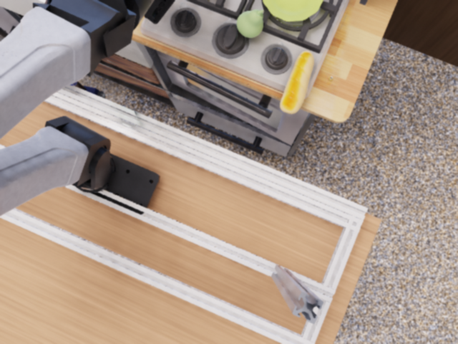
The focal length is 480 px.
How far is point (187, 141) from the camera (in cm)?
74.0
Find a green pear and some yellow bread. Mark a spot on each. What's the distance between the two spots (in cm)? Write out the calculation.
Green pear: at (245, 24), depth: about 72.0 cm
Yellow bread: at (298, 72), depth: about 73.0 cm
Gap in the image plane: about 10.6 cm
Depth gap = 73.0 - 72.0 = 1.0 cm
Distance = sqrt(gap in the image plane^2 + depth gap^2) = sqrt(10.6^2 + 1.0^2) = 10.6 cm
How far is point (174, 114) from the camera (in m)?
1.309
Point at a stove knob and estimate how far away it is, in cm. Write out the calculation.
Position in the image: (232, 41)
Edges: (221, 29), (239, 52)
Apparent size = sqrt((239 - 221)^2 + (52 - 29)^2) = 29 px
Actual size: about 4.6 cm
Depth = focal length * actual size / apparent size = 480 * 4.6 / 29 = 76.1 cm
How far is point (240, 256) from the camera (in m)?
0.722
